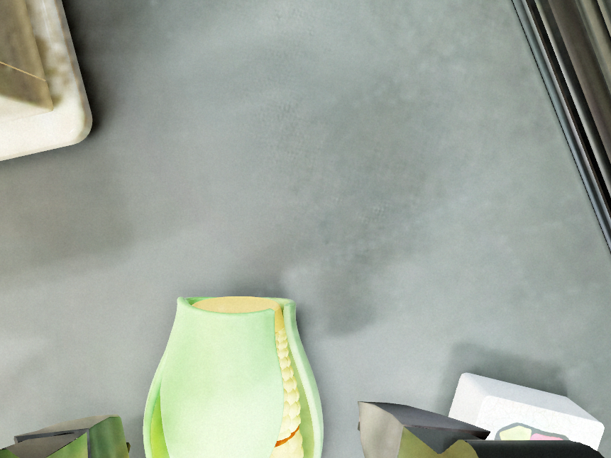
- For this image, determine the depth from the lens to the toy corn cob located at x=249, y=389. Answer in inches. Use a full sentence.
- The distance between the lens and the toy corn cob located at x=249, y=389 is 6.3 inches.
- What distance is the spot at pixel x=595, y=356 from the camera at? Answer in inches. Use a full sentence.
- The depth of the spot at pixel x=595, y=356 is 8.3 inches.
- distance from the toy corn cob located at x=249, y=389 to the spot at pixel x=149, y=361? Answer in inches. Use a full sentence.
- A straight line from the toy corn cob located at x=249, y=389 to the spot at pixel x=149, y=361 would be 2.1 inches long.
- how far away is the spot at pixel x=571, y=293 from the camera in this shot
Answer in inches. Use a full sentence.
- In camera coordinates, the spot at pixel x=571, y=293 has a depth of 8.2 inches.
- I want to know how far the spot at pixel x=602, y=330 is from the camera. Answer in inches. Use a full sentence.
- The spot at pixel x=602, y=330 has a depth from the camera of 8.3 inches.
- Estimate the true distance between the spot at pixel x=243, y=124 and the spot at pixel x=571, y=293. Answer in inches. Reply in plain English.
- Straight-line distance, the spot at pixel x=243, y=124 to the spot at pixel x=571, y=293: 4.6 inches.
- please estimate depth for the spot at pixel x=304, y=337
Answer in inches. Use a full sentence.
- The photo places the spot at pixel x=304, y=337 at a depth of 8.0 inches.
